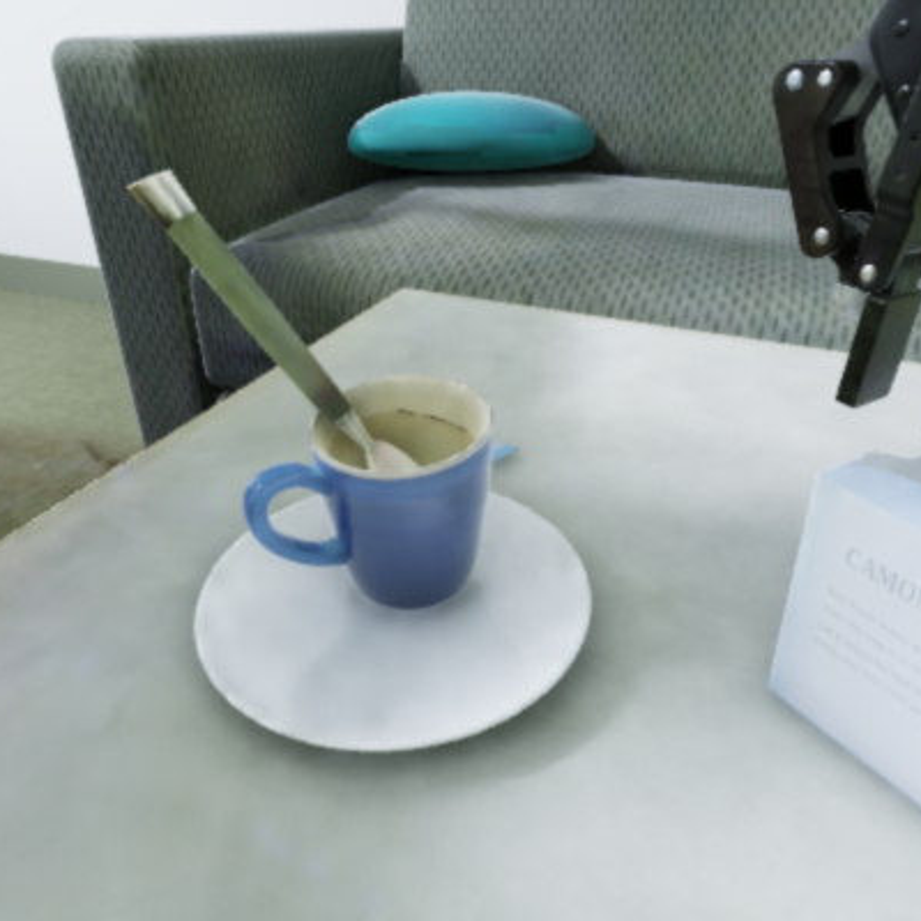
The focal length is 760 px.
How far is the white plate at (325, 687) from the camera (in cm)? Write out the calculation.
True size ≈ 13.4 cm
Opposite edges: (200, 661), (589, 597)
Size in pixels = √((589 − 200)² + (661 − 597)²) = 394 px
Depth = focal length × true size ÷ size in pixels = 760 × 13.4 ÷ 394 = 25.8 cm
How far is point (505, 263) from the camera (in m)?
0.71
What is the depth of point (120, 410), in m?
1.44
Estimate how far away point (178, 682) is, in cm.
25.7
